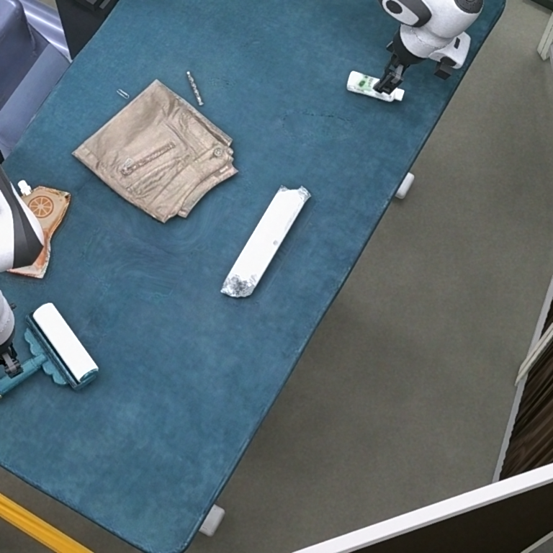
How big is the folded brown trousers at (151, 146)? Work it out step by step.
Real size ≈ 24.3 cm
Edges: (115, 115), (205, 192)
Size in the image = √((205 - 115)² + (192 - 115)²) = 118 px
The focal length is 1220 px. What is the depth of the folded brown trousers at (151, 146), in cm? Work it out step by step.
Distance = focal length · real size / size in the image = 1220 · 24.3 / 118 = 251.2 cm
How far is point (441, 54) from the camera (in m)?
2.18
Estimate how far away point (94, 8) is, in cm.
251.4
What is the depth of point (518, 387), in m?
2.95
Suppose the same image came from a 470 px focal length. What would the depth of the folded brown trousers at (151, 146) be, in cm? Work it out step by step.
Distance = focal length · real size / size in the image = 470 · 24.3 / 118 = 96.8 cm
